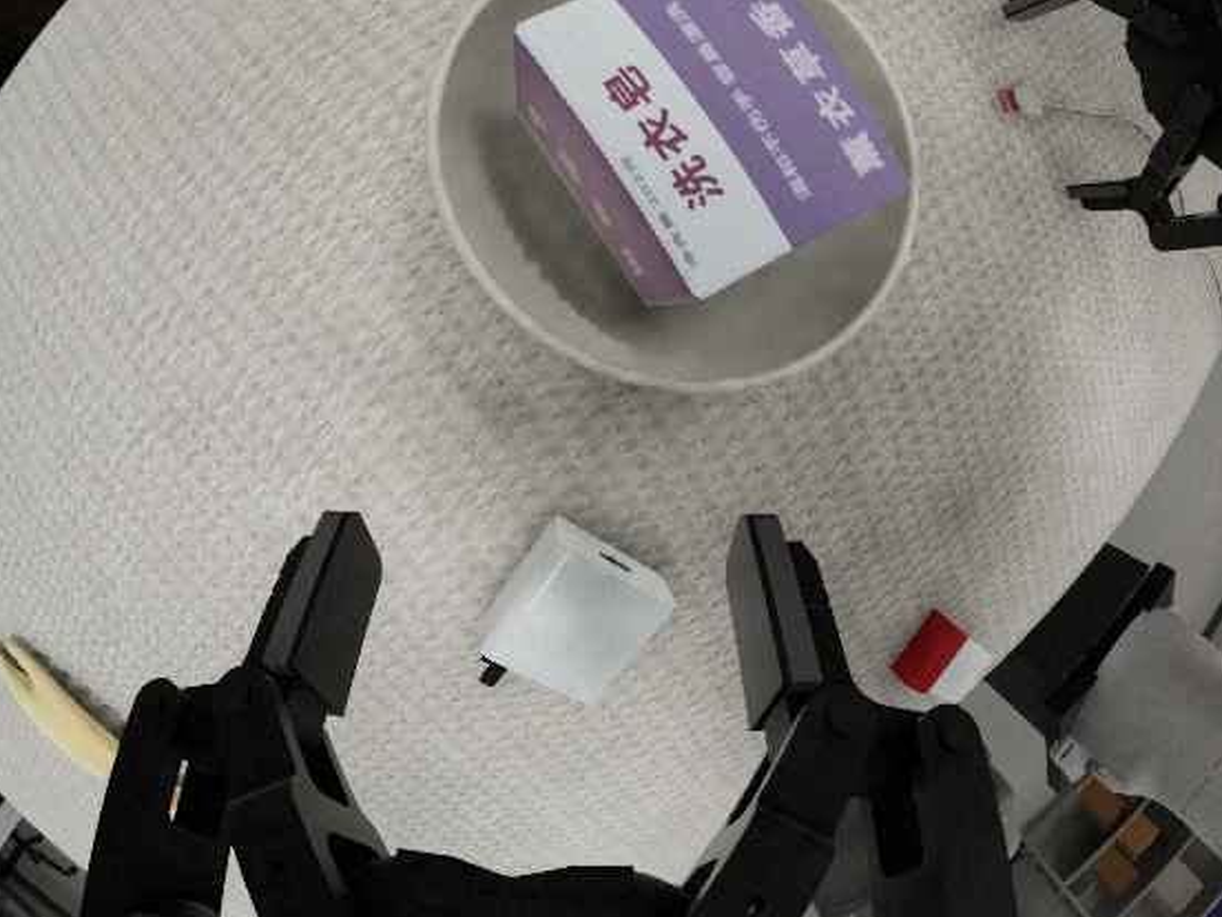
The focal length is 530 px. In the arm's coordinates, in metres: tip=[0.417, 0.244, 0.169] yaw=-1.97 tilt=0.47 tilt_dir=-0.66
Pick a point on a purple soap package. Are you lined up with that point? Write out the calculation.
Purple soap package: pixel (678, 156)
Going straight down, the gripper lands at: (539, 444)
Offset right in the picture ≈ 0.027 m
Offset up in the picture ≈ 0.077 m
Picture right, in the arm's axes = (cos(yaw), sin(yaw)) = (cos(-1.97), sin(-1.97)) = (-0.389, -0.921)
Picture up, in the arm's axes = (-sin(yaw), cos(yaw)) = (0.921, -0.389)
Move = offset right × picture right + offset up × picture up = 0.027 × (-0.389, -0.921) + 0.077 × (0.921, -0.389) = (0.060, -0.055) m
Target = tip + move = (0.417, 0.244) + (0.060, -0.055) = (0.477, 0.189) m
Length of the move = √(0.060² + (-0.055)²) = 0.081 m
Lined up (within 0.02 m)? 0.081 ≥ 0.02, so no
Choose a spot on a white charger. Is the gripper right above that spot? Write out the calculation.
White charger: pixel (565, 594)
Going straight down, the gripper lands at: (539, 444)
Offset right in the picture ≈ 0.007 m
Offset up in the picture ≈ -0.042 m
Picture right, in the arm's axes = (cos(yaw), sin(yaw)) = (cos(-1.97), sin(-1.97)) = (-0.389, -0.921)
Picture up, in the arm's axes = (-sin(yaw), cos(yaw)) = (0.921, -0.389)
Move = offset right × picture right + offset up × picture up = 0.007 × (-0.389, -0.921) + (-0.042) × (0.921, -0.389) = (-0.041, 0.010) m
Target = tip + move = (0.417, 0.244) + (-0.041, 0.010) = (0.376, 0.254) m
Length of the move = √((-0.041)² + 0.010²) = 0.042 m
Lined up (within 0.02 m)? 0.042 ≥ 0.02, so no
